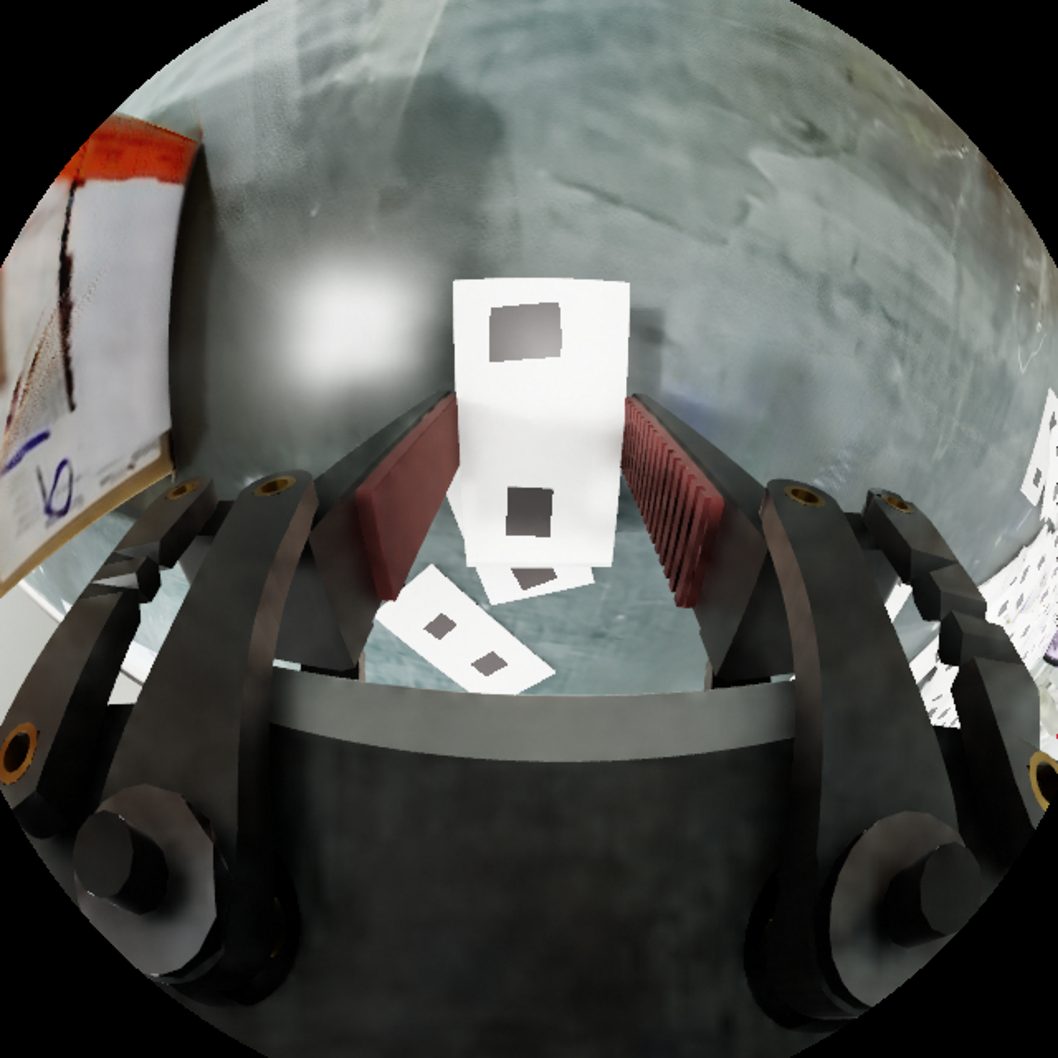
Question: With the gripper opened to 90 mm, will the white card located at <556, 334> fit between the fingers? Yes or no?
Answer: yes

